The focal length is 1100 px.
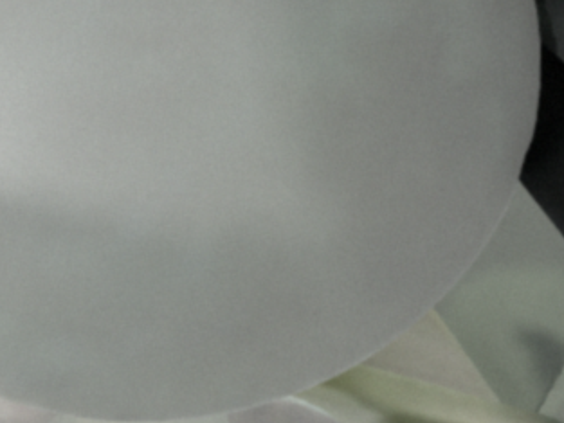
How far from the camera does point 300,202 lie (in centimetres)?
9.9

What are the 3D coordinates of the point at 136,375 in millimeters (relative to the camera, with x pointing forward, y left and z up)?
(109, 15, -16)

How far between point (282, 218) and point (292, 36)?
18mm

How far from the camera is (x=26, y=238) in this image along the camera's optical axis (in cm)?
9.6

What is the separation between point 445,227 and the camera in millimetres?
105

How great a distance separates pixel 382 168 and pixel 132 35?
0.026 meters

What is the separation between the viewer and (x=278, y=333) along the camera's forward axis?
0.357ft

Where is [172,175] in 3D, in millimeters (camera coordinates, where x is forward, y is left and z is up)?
(94, 9, 3)

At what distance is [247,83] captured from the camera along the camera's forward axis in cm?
9.1

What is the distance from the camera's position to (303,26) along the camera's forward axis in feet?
0.293

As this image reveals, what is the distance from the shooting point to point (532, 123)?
103mm

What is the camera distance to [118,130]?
0.091m

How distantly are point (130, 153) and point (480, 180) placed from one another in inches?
1.28

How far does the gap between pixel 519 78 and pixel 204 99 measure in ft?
0.092

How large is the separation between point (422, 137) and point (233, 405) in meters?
0.037

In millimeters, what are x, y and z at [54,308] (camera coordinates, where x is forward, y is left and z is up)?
(102, 21, -9)

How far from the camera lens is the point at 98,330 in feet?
0.342
